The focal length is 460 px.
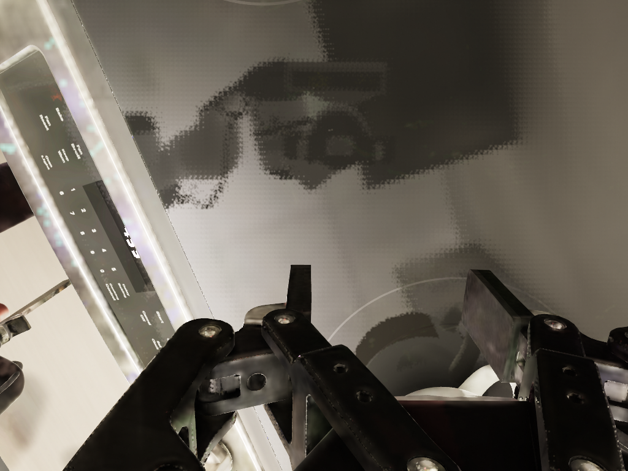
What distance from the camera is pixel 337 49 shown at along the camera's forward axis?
301 millimetres

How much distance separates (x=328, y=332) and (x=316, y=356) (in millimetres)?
274

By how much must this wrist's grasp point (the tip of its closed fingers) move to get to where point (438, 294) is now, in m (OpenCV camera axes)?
(0.069, 0.025, 0.183)

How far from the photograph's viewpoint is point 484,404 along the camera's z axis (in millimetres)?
95

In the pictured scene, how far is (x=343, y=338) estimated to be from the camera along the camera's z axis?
367 mm

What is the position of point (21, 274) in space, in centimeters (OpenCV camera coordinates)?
(-85.6, 11.4, 135.7)

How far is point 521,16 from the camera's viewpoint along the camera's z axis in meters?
0.294

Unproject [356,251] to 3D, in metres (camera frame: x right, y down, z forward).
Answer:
(0.031, 0.012, 0.344)

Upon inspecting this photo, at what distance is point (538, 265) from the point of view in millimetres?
347

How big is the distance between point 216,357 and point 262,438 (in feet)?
1.071

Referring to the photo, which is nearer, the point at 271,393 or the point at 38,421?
the point at 271,393

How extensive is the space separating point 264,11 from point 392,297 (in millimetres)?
219

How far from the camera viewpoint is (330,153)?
0.321 m

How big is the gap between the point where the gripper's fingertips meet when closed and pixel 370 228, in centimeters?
16.9

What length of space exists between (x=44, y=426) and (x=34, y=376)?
0.637ft

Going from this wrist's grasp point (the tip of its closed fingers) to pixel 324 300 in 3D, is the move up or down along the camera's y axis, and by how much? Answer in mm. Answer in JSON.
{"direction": "down", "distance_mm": 30}

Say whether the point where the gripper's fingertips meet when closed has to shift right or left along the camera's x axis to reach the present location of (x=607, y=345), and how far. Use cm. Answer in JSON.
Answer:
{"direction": "right", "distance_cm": 5.0}

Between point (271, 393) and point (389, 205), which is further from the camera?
point (389, 205)

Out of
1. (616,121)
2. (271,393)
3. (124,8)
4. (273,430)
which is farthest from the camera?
(273,430)

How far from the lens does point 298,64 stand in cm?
30.3

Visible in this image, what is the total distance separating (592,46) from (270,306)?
28.9cm

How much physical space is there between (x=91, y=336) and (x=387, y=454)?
1.540m

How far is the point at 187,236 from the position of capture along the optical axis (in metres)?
0.341

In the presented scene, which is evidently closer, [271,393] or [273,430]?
[271,393]

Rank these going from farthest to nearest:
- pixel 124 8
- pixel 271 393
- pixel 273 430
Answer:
pixel 273 430 → pixel 124 8 → pixel 271 393

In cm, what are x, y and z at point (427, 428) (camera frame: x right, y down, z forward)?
(2.1, 3.7, 8.8)

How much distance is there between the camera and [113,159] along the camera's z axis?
320mm
